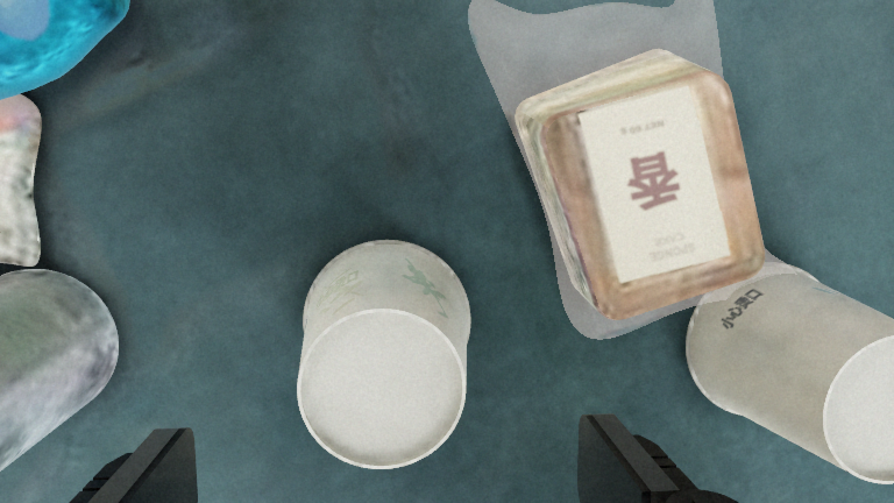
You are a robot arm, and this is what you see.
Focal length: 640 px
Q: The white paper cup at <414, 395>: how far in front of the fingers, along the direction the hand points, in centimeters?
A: Roughly 5.4 cm ahead of the tips.
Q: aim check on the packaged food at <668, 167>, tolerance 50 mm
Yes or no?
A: No
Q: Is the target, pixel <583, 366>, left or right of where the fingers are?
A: Pixel <583, 366>? right.
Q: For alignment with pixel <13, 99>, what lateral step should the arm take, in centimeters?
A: Estimate: 14.7 cm left.
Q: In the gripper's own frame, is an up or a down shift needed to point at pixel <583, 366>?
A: You'd move down.
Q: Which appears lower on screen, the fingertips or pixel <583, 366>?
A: In the camera image, the fingertips appear lower than pixel <583, 366>.
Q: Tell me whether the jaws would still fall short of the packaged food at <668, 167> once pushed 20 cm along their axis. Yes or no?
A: No
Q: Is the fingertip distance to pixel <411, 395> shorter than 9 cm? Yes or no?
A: Yes
